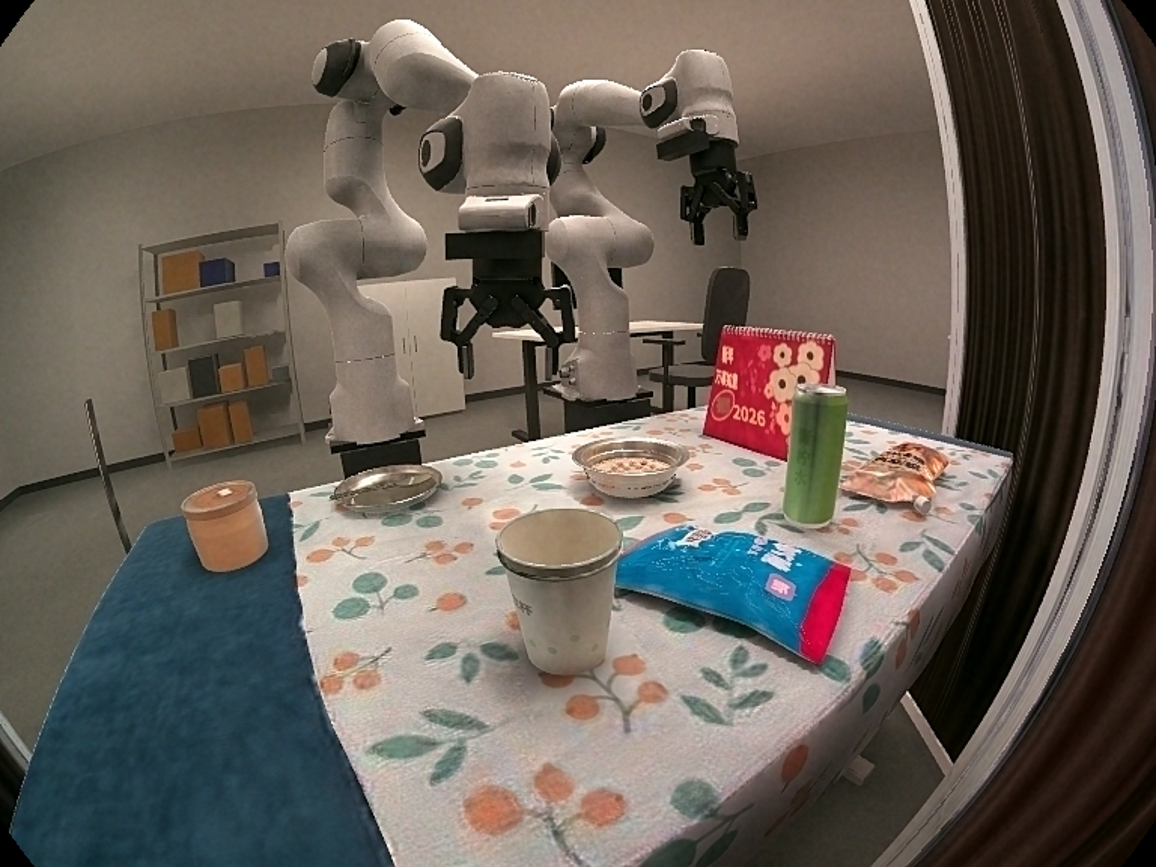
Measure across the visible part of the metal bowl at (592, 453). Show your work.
Real size ≈ 10.2 cm
Edges: (582, 467), (678, 467)
Apparent size = 678 - 582 = 96 px
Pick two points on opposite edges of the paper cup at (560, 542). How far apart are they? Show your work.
Real size ≈ 7.0 cm
Edges: (495, 542), (621, 542)
Apparent size = 621 - 495 = 126 px
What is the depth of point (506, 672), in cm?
27.0
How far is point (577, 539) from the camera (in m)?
0.30
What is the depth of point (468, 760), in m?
0.20
